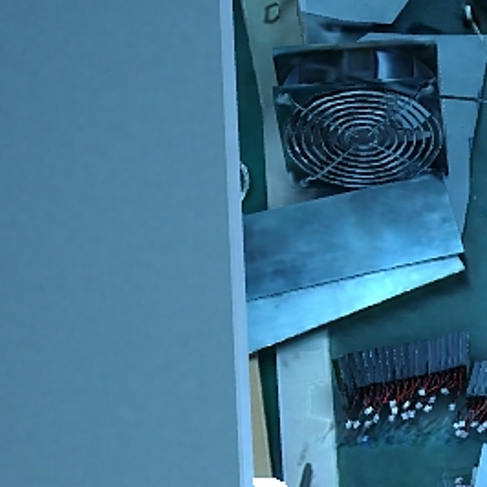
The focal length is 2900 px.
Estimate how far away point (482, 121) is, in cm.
227.0
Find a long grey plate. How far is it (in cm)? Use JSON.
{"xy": [431, 227], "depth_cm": 219.3}
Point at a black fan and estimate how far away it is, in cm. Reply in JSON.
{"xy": [350, 119], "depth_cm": 217.5}
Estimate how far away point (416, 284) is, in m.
2.165
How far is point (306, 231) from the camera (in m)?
2.198
